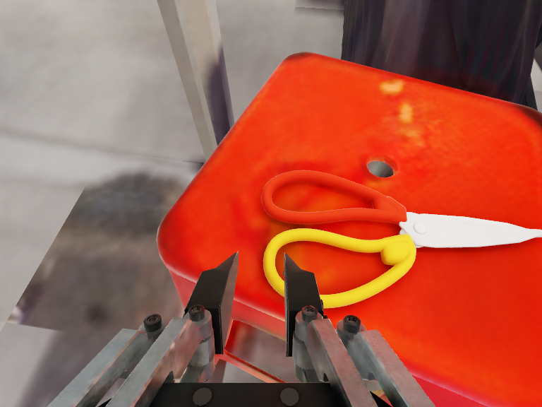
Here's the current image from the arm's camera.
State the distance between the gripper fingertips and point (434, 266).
0.116 m

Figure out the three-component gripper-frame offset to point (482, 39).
0.203 m right; 0.147 m up; 0.148 m forward

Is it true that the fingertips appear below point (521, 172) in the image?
yes

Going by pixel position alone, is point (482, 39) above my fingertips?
yes

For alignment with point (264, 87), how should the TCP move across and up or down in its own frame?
0.001 m left; 0.107 m up

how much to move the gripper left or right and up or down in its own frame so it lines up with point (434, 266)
0.113 m right; 0.017 m down

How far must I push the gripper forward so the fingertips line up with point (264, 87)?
0.157 m

